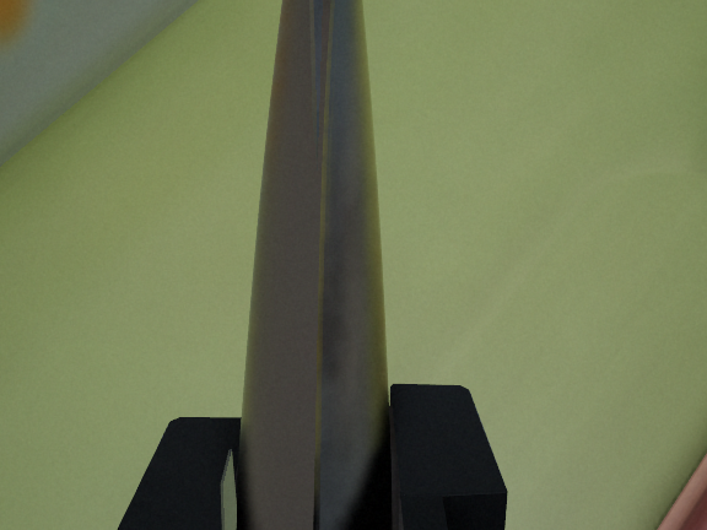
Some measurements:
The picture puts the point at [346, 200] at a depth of 9.0 centimetres.
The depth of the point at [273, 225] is 8.9 centimetres.
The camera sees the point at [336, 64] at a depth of 10.2 centimetres.
